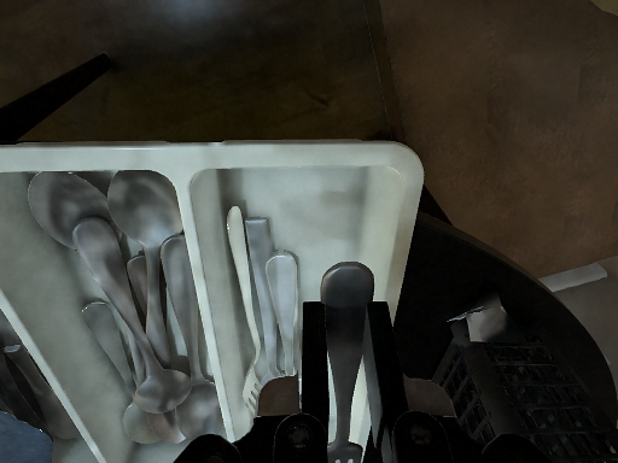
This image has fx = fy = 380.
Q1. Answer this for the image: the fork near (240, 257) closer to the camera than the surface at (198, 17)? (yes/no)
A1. yes

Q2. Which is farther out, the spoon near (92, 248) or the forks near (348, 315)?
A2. Checking the spoon near (92, 248) against the forks near (348, 315), the farther from the camera turns out to be the spoon.

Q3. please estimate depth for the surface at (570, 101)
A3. Along the camera's viewing axis, the surface at (570, 101) is 0.951 m out.

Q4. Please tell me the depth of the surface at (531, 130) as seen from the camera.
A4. The surface at (531, 130) sits 0.987 m from the camera.

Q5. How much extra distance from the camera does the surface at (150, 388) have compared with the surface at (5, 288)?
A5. The surface at (150, 388) is farther from the camera than the surface at (5, 288) by 0.078 m.

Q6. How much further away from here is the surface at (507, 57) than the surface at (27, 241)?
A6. From the camera, the surface at (507, 57) is more distant than the surface at (27, 241) by 0.689 m.

